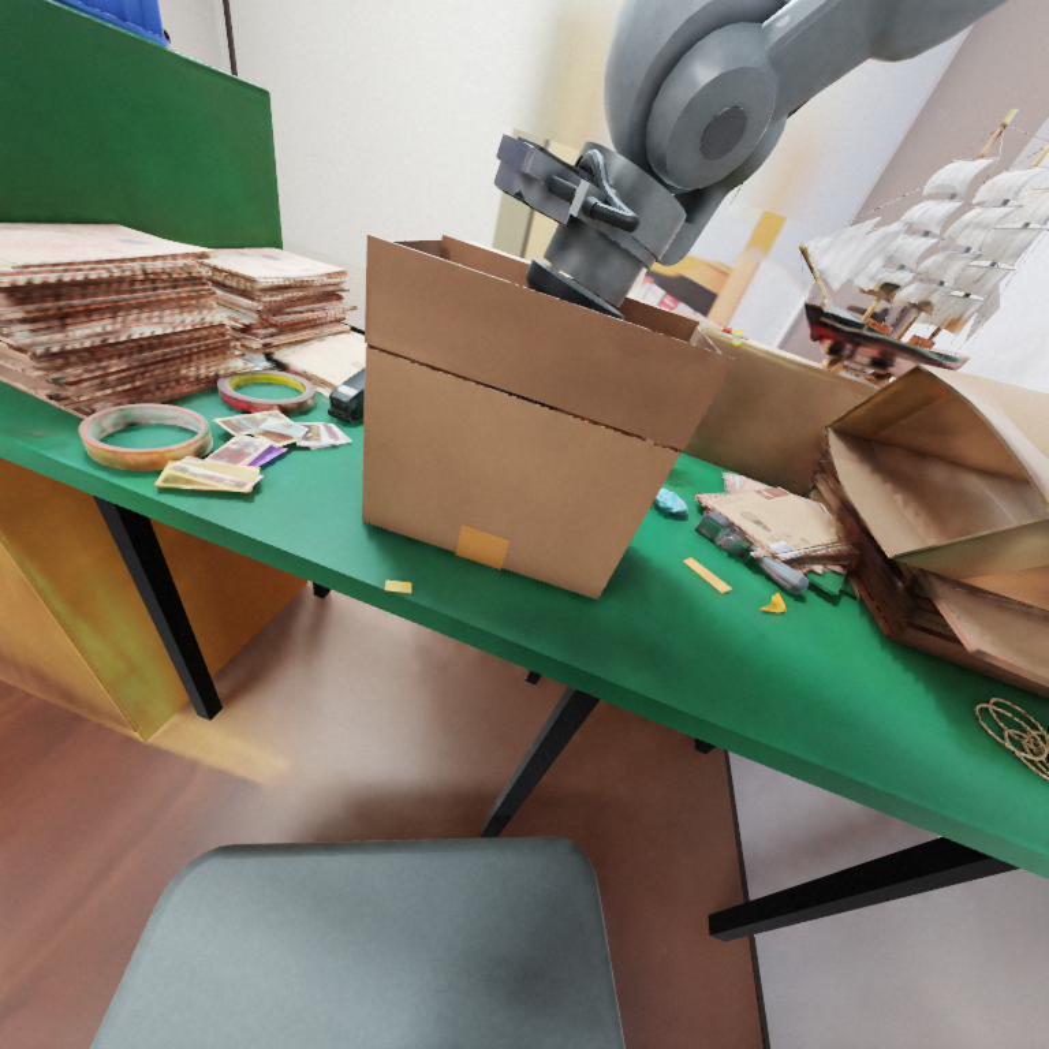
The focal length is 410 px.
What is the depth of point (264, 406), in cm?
44.2
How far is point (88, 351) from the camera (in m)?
0.352
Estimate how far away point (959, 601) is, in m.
0.365
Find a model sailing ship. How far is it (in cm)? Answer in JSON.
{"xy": [885, 362], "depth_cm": 56.3}
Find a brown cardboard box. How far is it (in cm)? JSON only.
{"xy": [443, 306], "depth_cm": 24.6}
